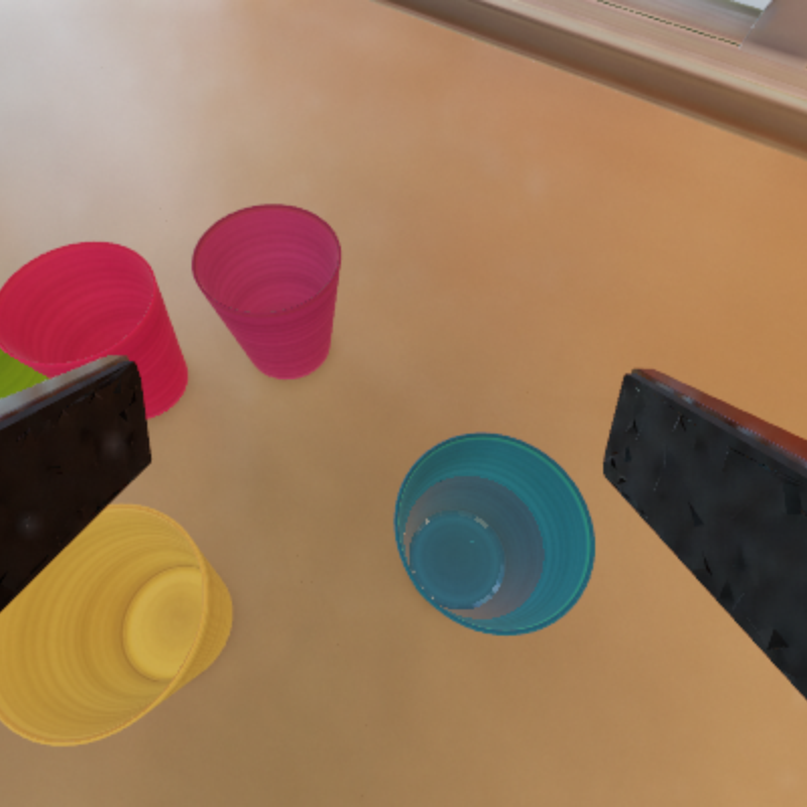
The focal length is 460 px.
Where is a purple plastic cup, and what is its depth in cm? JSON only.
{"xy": [283, 287], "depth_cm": 30.0}
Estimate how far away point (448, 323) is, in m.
0.32
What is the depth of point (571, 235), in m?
0.36
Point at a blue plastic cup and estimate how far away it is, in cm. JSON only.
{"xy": [507, 561], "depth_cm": 20.5}
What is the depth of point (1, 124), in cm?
41.4
